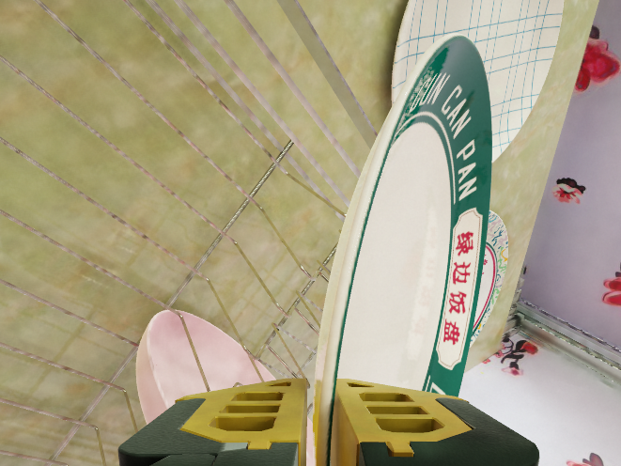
### Which object lies further away from the lens, pixel <317, 20> or the white plate at <410, 327>?
pixel <317, 20>

### More than 23 inches between the camera and pixel <22, 232>?
no

### If you measured from the camera, how much farther would pixel <575, 87> be than pixel <47, 46>, in inches? Digits only.
19.7

### Compute the depth of pixel <603, 79> in camera coordinates. (in inches) Digits only.
29.7

### For this image, determine the depth of pixel <4, 141>. (in inches) Digits only.
10.0

### What is the depth value of pixel <116, 170>, in inches? Digits only.
13.1

### How far off is pixel <603, 79> from the white plate at <410, 327>, in inches? Digits only.
27.0

### Say how far pixel <116, 170> is from pixel <575, 87>. (in inches) Digits only.
26.9

